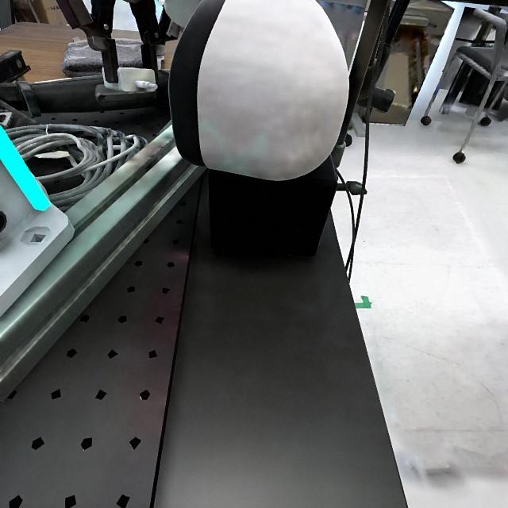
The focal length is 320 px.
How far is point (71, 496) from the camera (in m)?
0.159
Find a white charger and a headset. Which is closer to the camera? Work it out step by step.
White charger: pixel (141, 81), depth ≈ 32.4 cm
Headset: pixel (279, 82), depth ≈ 15.7 cm
Comparison: 15.7 < 32.4
Closer: headset
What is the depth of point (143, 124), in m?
0.405
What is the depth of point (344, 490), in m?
0.177
